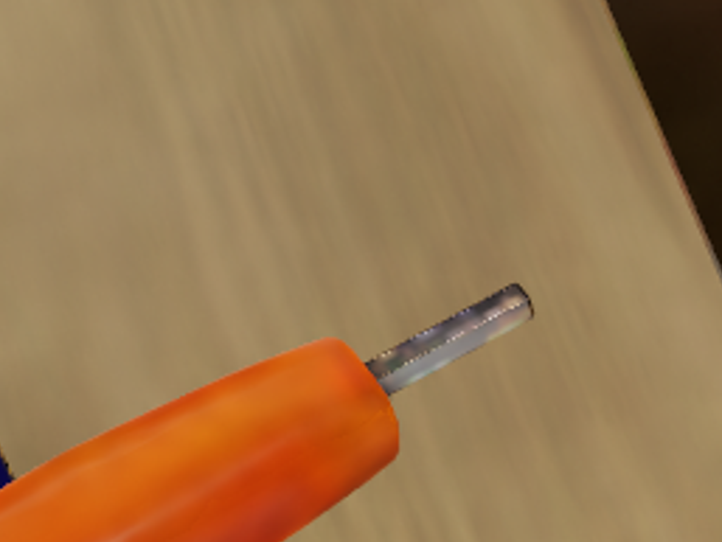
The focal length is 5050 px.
What distance is the surface at x=237, y=425 from the camera at? roughly 0.521 meters
How far is the surface at x=102, y=529 from where the picture was taken? roughly 0.514 meters
Looking at this photo, what's the depth of the surface at x=181, y=439? roughly 0.520 meters
